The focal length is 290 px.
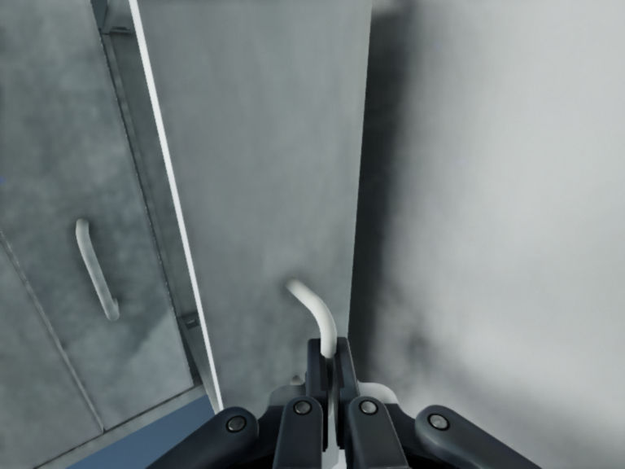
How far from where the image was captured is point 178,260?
13.56 inches

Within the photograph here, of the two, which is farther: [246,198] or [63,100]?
[63,100]

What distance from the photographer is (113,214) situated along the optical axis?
0.197 m

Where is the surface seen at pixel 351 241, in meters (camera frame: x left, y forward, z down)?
(-0.019, 0.142, 0.003)

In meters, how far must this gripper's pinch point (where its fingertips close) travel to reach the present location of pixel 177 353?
0.196

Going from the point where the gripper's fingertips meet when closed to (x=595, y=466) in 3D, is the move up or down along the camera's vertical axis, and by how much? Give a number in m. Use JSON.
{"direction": "down", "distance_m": 0.024}

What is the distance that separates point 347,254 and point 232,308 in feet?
0.196

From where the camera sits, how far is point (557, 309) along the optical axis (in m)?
0.097

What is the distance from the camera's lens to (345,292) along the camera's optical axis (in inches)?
6.07

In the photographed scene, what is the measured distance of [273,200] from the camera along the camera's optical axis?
0.108 meters

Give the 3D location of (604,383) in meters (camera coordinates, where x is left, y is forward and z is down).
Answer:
(-0.092, 0.091, 0.047)

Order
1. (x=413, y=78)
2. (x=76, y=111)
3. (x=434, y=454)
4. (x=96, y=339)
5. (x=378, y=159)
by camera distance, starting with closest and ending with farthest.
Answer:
(x=434, y=454)
(x=413, y=78)
(x=378, y=159)
(x=76, y=111)
(x=96, y=339)

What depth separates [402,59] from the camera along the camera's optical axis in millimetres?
120

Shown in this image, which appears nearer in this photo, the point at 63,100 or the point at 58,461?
the point at 63,100

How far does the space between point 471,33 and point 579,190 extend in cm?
6.1

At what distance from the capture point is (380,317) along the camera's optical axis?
17.5 cm

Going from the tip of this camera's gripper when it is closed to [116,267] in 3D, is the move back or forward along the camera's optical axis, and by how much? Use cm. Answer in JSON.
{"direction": "forward", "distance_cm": 7.9}

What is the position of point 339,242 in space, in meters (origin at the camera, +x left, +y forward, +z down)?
(-0.013, 0.137, 0.004)

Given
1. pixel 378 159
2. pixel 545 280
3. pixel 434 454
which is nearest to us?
pixel 434 454

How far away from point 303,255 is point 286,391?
5.3 cm

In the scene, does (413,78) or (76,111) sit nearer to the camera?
(413,78)

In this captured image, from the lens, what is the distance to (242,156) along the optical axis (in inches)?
3.75

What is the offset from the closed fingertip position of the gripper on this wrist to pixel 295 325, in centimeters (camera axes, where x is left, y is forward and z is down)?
(1.5, 0.9, -1.2)

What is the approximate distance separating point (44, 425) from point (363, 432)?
0.913 ft

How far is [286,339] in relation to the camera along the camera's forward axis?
0.142 meters

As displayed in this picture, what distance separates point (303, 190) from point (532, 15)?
0.086m

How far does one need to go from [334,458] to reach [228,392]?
0.483 ft
